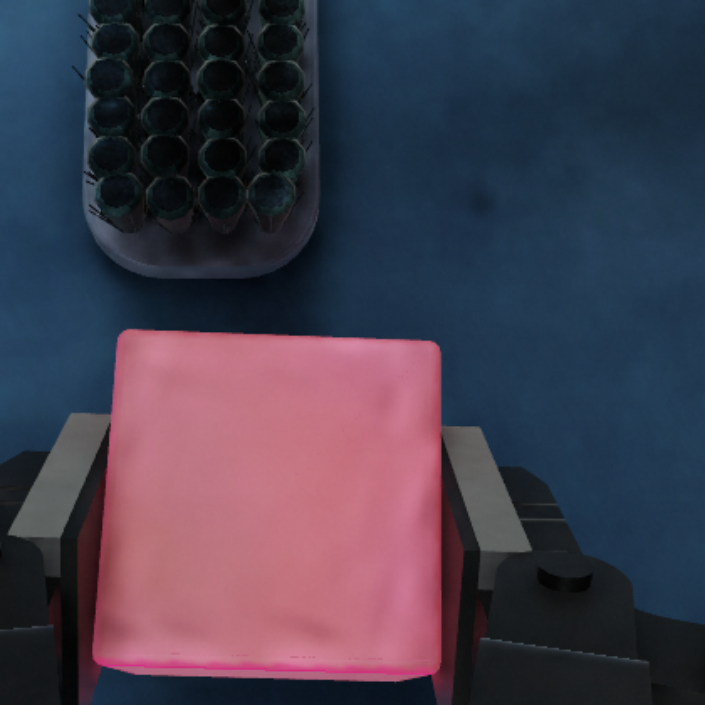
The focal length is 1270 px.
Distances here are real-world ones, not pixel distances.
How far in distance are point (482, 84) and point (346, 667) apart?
11.7 cm

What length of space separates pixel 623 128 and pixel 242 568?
0.385ft

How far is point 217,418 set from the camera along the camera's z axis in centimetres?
13.7

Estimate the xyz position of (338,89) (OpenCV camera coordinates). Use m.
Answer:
(-0.002, -0.045, 0.214)

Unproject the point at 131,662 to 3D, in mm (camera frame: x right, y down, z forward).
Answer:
(-22, 31, 130)

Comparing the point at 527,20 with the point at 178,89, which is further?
the point at 527,20

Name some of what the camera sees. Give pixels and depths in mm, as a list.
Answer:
- pink cube (291, 532): 134 mm

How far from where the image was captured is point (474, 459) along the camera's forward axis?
0.468ft

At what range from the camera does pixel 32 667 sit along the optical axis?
0.086m

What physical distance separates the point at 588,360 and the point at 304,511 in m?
0.084

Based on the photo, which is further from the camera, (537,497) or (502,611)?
(537,497)

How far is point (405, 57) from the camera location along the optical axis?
0.216 meters

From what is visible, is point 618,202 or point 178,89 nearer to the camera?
point 178,89

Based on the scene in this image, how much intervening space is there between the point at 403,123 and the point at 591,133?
32 mm

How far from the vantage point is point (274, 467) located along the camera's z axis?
136mm

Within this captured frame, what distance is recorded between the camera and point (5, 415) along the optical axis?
0.647 feet

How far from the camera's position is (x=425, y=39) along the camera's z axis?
0.217m

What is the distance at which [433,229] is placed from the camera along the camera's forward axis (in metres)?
0.209
